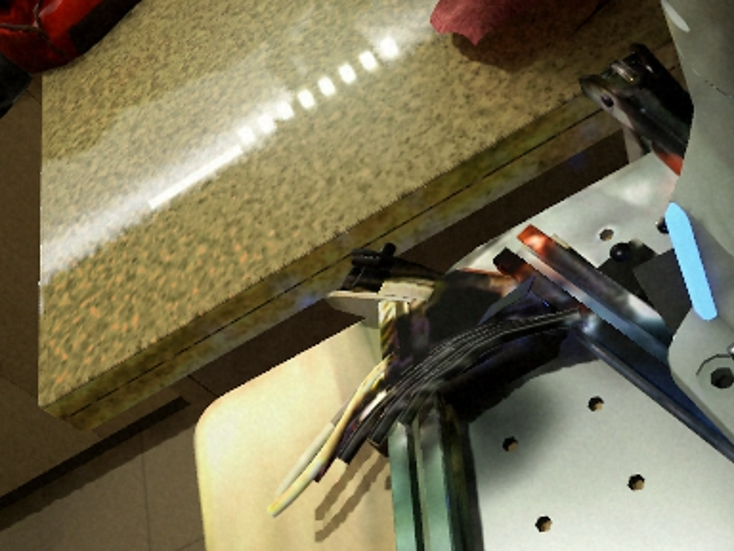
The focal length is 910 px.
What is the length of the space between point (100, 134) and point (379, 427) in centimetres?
42.2

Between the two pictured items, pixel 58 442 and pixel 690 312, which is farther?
pixel 58 442

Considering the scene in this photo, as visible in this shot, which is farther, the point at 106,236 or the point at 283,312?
the point at 106,236

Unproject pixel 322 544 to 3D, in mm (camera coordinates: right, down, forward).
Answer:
(-21, 126, 429)

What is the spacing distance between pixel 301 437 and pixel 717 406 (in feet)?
0.709

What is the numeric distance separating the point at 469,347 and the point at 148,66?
1.493ft

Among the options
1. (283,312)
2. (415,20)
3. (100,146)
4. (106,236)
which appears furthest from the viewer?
(100,146)

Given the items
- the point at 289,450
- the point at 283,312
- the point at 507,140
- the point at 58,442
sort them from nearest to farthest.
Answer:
the point at 289,450, the point at 507,140, the point at 283,312, the point at 58,442

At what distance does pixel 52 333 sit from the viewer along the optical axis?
60.4cm

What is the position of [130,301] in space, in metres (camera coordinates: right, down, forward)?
(-0.152, 0.017, 0.582)

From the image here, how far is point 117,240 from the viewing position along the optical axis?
0.626 m

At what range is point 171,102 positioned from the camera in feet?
2.268

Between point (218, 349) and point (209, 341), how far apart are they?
0.010 m

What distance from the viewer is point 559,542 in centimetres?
36.9

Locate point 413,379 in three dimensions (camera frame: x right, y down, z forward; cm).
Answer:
(2.1, 4.7, 41.3)

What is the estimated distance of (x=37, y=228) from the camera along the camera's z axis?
1259 mm

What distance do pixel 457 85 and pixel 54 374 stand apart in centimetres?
31.2

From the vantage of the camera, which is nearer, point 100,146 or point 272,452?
point 272,452

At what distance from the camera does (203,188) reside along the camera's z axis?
2.002 ft

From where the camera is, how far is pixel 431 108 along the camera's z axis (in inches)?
21.38

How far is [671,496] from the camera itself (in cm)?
35.9

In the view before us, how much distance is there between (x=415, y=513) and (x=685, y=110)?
21.8 centimetres

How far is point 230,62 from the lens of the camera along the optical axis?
2.234 ft
